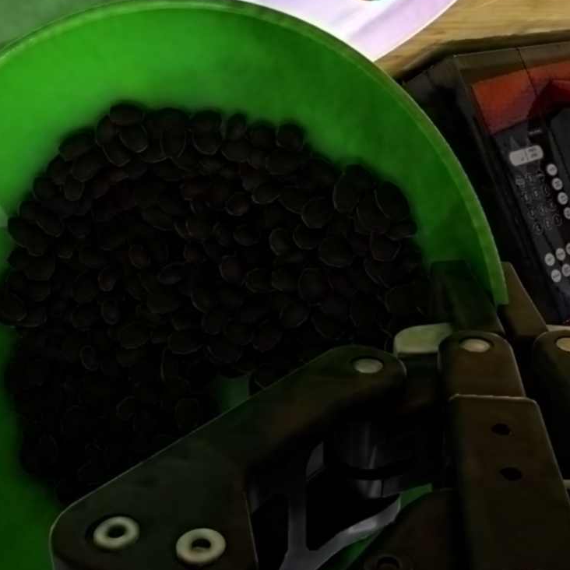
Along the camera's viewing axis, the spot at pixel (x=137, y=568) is 8cm out.
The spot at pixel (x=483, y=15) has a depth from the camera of 59cm.
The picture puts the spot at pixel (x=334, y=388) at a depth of 12cm.
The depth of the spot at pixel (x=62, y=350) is 23cm.
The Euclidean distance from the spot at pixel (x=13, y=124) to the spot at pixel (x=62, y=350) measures 6cm.
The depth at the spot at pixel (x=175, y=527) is 9cm.
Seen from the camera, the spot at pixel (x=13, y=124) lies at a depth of 20cm.
